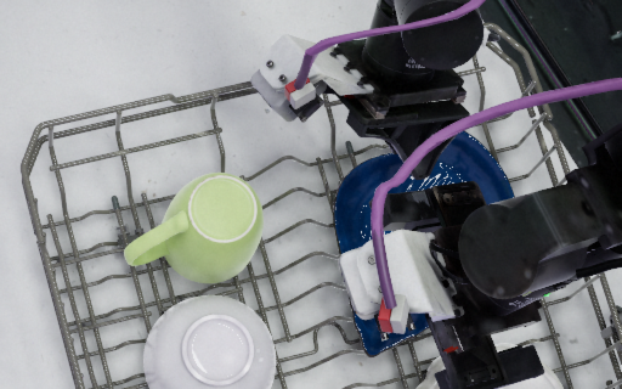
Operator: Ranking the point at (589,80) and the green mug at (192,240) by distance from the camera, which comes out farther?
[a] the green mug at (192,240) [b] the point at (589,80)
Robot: [b] the point at (589,80)
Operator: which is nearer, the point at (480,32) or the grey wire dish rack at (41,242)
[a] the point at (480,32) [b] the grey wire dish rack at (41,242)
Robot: [a] the point at (480,32)
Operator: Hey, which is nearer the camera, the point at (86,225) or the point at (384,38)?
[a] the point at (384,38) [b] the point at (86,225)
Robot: [a] the point at (384,38)
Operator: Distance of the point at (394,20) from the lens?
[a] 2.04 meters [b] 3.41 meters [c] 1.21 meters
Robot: [c] 1.21 meters
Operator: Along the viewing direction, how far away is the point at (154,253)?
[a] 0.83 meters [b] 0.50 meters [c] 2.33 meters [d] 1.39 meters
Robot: [d] 1.39 meters
